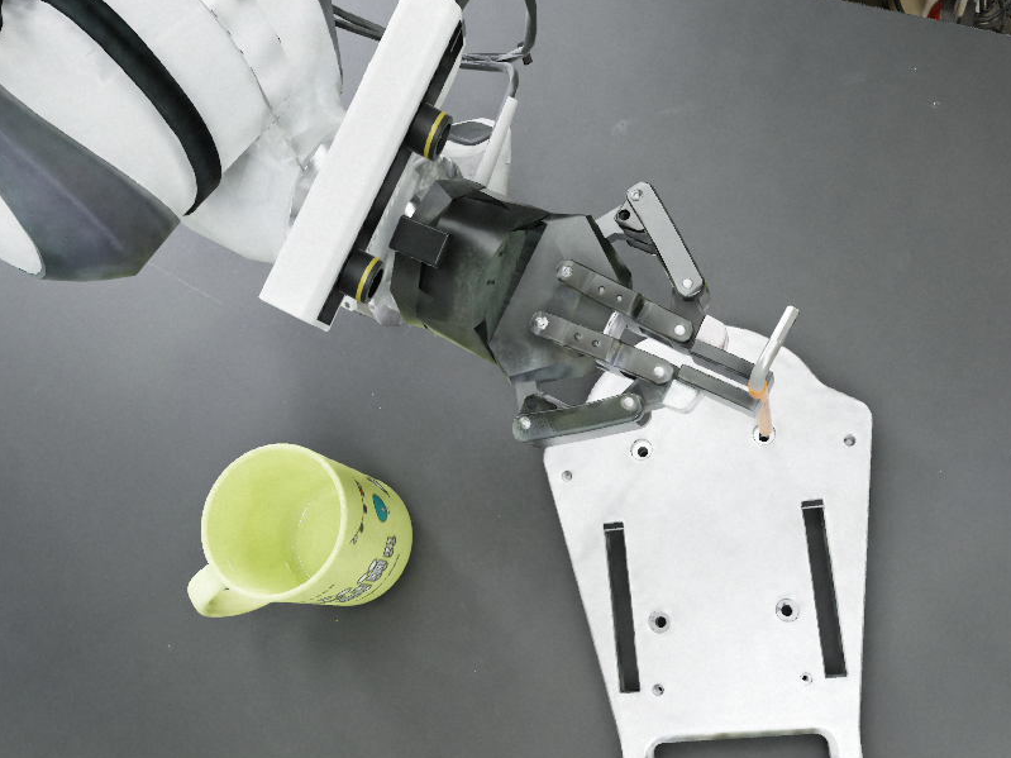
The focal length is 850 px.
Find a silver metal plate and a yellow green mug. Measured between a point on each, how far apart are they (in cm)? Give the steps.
Silver metal plate: at (726, 516), depth ≈ 48.2 cm
Yellow green mug: at (356, 533), depth ≈ 46.2 cm
Gap in the image plane ≈ 20.5 cm
Depth gap = 48.2 - 46.2 = 2.0 cm
Total distance = sqrt(gap in the image plane^2 + depth gap^2) = sqrt(20.5^2 + 2.0^2) = 20.6 cm
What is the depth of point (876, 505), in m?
0.486
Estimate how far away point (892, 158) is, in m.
0.520
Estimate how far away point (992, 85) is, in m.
0.515
